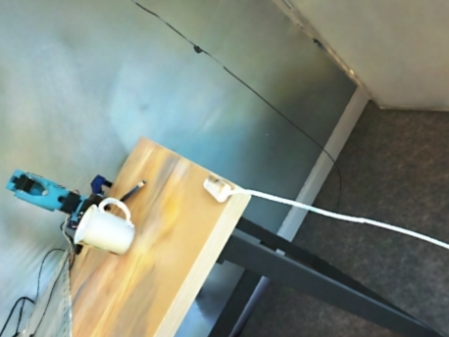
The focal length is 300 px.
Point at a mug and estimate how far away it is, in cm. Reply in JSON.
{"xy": [106, 231], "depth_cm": 58.7}
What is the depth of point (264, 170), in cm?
129.6
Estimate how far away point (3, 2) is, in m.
0.85
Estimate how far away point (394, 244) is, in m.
1.05
